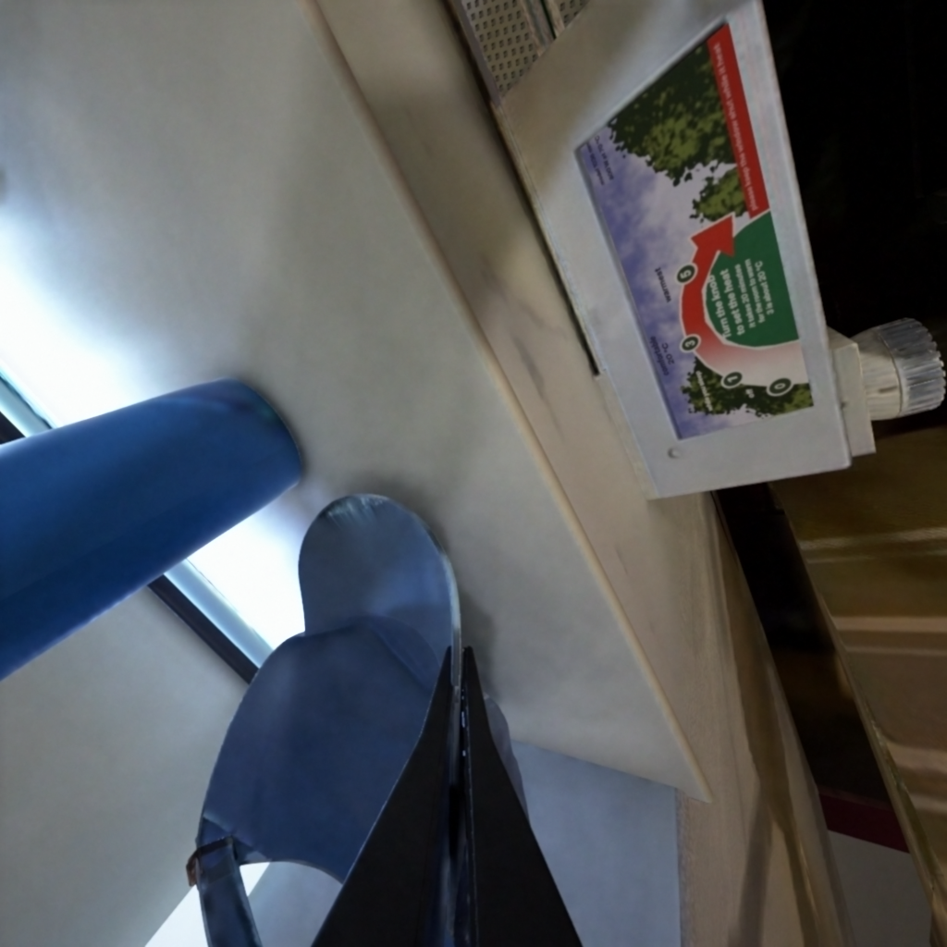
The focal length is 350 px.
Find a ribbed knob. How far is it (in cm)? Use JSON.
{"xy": [926, 373], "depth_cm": 20.1}
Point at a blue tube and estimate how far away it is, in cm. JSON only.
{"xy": [159, 485], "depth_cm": 14.2}
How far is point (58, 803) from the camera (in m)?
0.248
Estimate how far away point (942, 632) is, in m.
0.368
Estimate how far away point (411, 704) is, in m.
0.273
